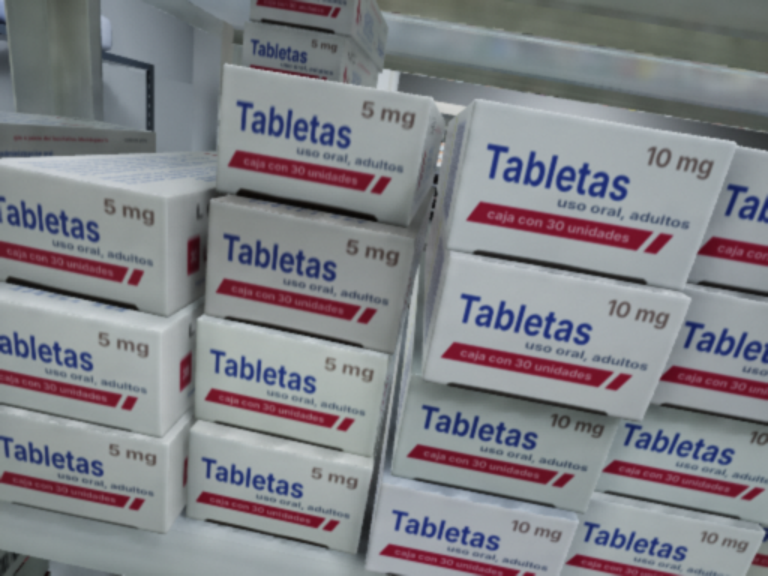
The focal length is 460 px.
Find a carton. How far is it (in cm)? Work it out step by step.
Position in the image: (363, 128)
Edges: (315, 211), (336, 82)
Span in the image = sqrt((336 - 315)^2 + (211 - 82)^2) = 131 px
True span: about 2.6 cm
Depth = focal length * true span / span in the image = 460 * 2.6 / 131 = 9.1 cm
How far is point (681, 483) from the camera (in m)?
0.104
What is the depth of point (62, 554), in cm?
12.1
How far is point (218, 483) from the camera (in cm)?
10.8
